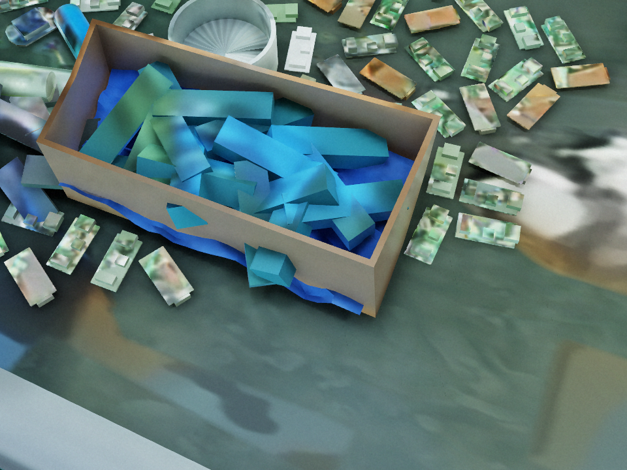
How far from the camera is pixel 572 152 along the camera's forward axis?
446 mm

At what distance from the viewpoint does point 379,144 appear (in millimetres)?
416

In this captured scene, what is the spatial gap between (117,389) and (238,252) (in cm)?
8.9

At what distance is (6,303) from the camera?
1.323 ft

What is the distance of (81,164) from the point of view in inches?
14.92

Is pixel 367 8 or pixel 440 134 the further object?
pixel 367 8

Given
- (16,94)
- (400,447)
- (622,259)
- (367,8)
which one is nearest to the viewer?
(400,447)

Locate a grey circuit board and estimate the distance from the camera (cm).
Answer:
(497, 161), 43.8 cm

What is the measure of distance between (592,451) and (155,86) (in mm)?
279

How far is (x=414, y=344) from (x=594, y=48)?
0.222 metres

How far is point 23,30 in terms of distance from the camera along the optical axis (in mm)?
482

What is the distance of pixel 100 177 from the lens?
0.386 meters

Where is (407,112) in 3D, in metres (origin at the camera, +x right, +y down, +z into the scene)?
(0.045, -0.059, 0.387)

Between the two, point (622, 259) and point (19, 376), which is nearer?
point (19, 376)

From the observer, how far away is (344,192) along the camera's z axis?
393 mm

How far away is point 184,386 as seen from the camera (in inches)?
15.07

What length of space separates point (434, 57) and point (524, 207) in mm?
111

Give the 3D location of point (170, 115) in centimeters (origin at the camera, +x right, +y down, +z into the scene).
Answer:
(-7.4, -6.2, 40.9)
